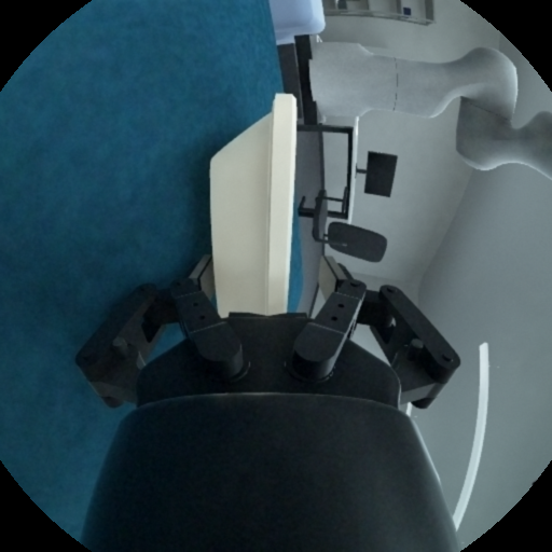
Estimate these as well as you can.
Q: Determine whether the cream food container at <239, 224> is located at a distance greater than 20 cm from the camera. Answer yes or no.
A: No
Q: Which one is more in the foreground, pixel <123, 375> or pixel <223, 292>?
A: The nearer to the camera, of pixel <123, 375> and pixel <223, 292>, is pixel <123, 375>.
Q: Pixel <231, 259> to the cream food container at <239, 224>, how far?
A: The straight-line distance between pixel <231, 259> and the cream food container at <239, 224> is 2.1 cm.
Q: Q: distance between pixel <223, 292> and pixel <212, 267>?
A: As the crow flies, pixel <223, 292> to pixel <212, 267> is 1.7 cm.
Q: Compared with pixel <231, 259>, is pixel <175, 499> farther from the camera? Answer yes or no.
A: No
